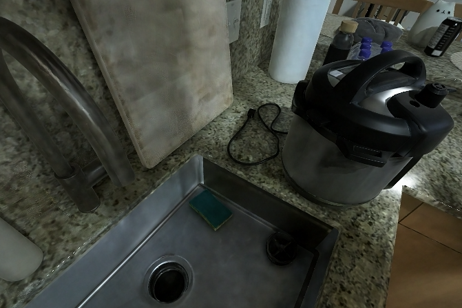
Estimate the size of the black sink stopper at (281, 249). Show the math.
True size ≈ 8.2 cm
Edge pixels: (281, 232), (281, 265)
Size in pixels = 265 - 232 = 33 px
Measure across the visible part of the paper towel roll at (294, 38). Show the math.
True size ≈ 15.2 cm
Edge pixels: (274, 35), (316, 43)
Size in pixels = √((316 - 274)² + (43 - 35)²) = 43 px
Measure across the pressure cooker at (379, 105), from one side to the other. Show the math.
True size ≈ 15.7 cm
Edge pixels: (369, 147), (395, 49)
Size in pixels = √((395 - 369)² + (147 - 49)²) = 101 px
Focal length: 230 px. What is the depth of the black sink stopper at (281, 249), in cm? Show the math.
Depth = focal length · true size / size in pixels = 230 · 8.2 / 33 = 57.2 cm
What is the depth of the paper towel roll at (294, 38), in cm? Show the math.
Depth = focal length · true size / size in pixels = 230 · 15.2 / 43 = 81.3 cm
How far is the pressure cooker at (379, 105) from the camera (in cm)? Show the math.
Depth = focal length · true size / size in pixels = 230 · 15.7 / 101 = 35.8 cm
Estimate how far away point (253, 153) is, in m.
0.614
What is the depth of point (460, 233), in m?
0.586
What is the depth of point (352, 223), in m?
0.486
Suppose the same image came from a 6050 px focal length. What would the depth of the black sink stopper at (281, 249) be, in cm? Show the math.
Depth = focal length · true size / size in pixels = 6050 · 8.2 / 33 = 1503.3 cm
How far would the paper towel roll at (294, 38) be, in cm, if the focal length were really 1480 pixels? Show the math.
Depth = focal length · true size / size in pixels = 1480 · 15.2 / 43 = 523.2 cm
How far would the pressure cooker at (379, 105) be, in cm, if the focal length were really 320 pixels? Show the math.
Depth = focal length · true size / size in pixels = 320 · 15.7 / 101 = 49.7 cm
